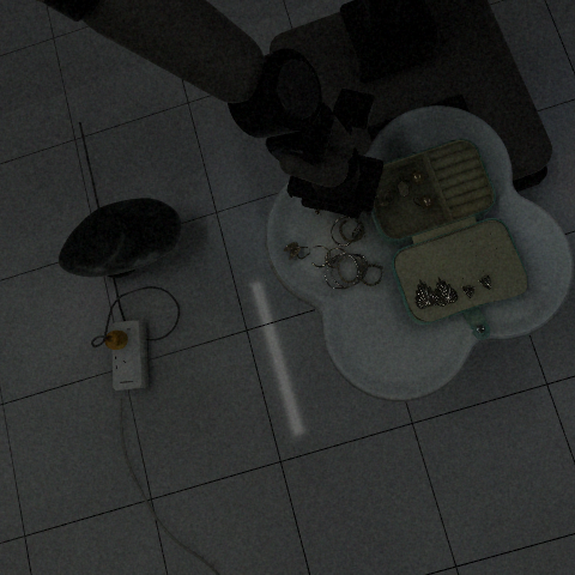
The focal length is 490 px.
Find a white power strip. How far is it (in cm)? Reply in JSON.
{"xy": [134, 362], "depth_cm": 111.4}
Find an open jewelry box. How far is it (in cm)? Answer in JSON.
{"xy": [462, 191], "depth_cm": 65.2}
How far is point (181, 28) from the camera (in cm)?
33.1
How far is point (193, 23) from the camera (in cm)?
33.5
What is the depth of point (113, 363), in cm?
111.8
